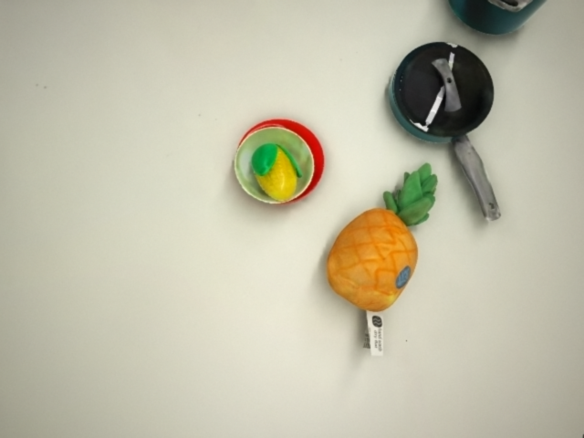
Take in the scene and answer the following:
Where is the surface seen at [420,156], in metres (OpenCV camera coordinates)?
(0.147, -0.072, 0.561)

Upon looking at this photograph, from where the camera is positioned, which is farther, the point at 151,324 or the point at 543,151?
the point at 543,151

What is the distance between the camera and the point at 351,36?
584 millimetres

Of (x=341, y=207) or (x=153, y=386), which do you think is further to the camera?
(x=341, y=207)

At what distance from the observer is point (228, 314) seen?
0.515 m

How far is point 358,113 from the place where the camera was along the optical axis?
1.857ft

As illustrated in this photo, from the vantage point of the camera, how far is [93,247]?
519 millimetres

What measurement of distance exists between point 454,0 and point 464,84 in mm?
120

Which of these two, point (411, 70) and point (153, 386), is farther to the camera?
point (411, 70)

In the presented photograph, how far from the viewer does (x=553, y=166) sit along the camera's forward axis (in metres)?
0.569

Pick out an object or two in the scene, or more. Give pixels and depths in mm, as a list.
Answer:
- orange pineapple [361,252]: 456 mm

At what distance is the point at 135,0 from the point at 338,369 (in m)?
0.480

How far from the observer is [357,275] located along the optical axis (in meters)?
0.453

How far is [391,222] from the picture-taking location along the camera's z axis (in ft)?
1.552

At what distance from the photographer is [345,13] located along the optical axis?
58.9 centimetres

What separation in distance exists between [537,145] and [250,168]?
0.336 metres

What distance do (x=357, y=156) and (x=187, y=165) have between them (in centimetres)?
19.1

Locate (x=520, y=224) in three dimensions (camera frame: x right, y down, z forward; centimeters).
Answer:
(25.9, 0.6, 55.3)
